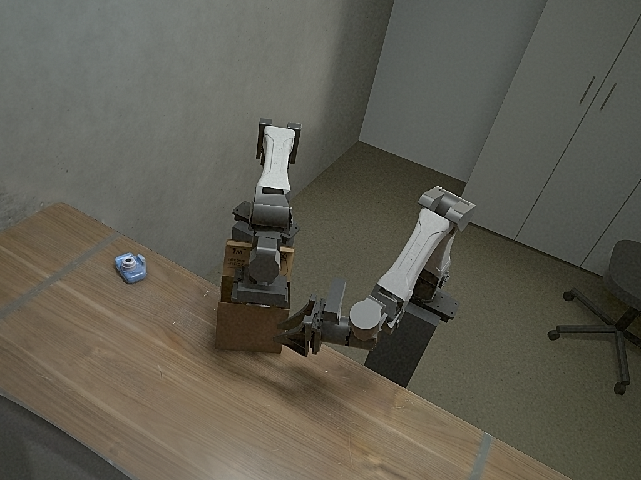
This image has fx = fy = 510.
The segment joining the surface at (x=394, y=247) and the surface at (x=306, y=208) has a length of 0.58 meters.
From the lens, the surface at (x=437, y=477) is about 1.01 meters away.
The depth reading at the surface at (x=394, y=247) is 2.92 meters.
